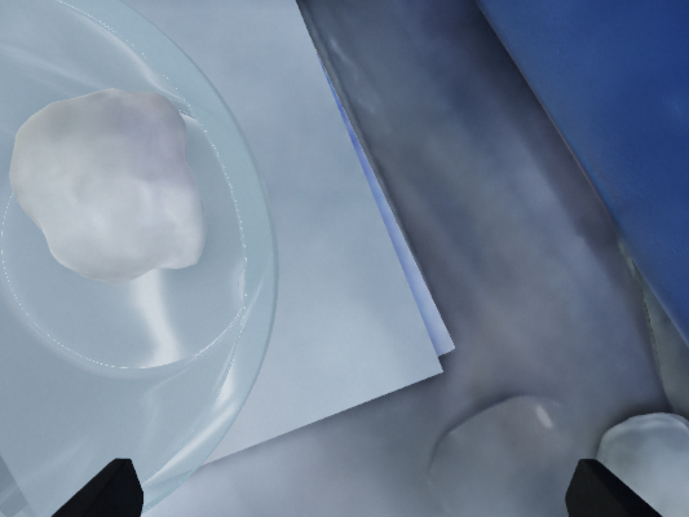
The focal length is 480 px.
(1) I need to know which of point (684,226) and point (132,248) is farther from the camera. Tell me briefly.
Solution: Of point (684,226) and point (132,248), the more distant from the viewpoint is point (132,248).
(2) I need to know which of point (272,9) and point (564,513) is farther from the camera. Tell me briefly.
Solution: Of point (272,9) and point (564,513), the more distant from the viewpoint is point (564,513).
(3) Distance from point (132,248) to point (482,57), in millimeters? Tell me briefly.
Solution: The estimated distance from point (132,248) to point (482,57) is 207 millimeters.
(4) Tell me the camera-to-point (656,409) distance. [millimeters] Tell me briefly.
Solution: Point (656,409) appears at a camera distance of 283 millimeters.
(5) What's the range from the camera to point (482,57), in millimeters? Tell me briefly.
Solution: Point (482,57) lies at roughly 261 millimeters from the camera.
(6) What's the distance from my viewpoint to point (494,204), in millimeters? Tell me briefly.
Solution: From the viewpoint of this photo, point (494,204) is 269 millimeters away.
